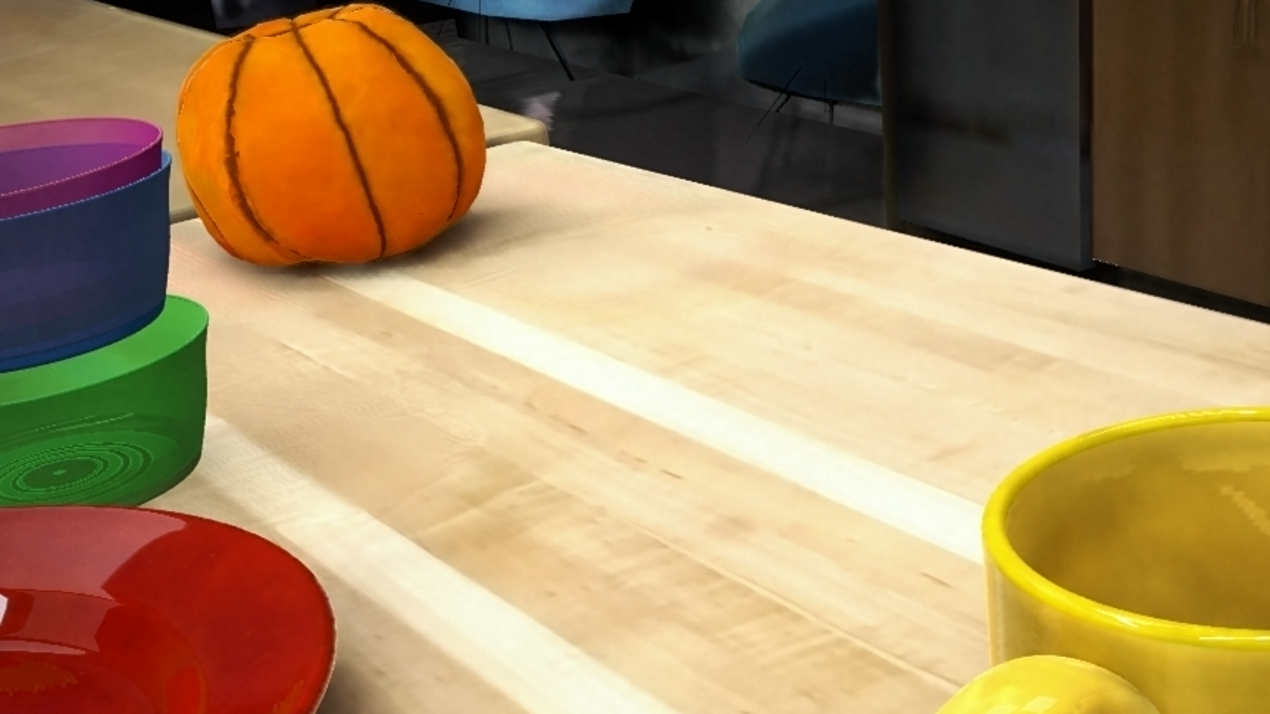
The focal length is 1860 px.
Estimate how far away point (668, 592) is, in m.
0.513
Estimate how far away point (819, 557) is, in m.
0.524
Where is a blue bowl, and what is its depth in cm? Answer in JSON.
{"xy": [81, 254], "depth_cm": 56.3}
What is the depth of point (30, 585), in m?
0.521
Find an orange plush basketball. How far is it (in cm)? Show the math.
Position in the image: (290, 169)
Edges: (179, 172), (480, 104)
Apparent span = √((480 − 179)² + (172 − 104)²) = 309 px
Real span ≈ 13.8 cm
Distance from the camera = focal length × real span ÷ apparent span = 1860 × 13.8 ÷ 309 = 83.1 cm
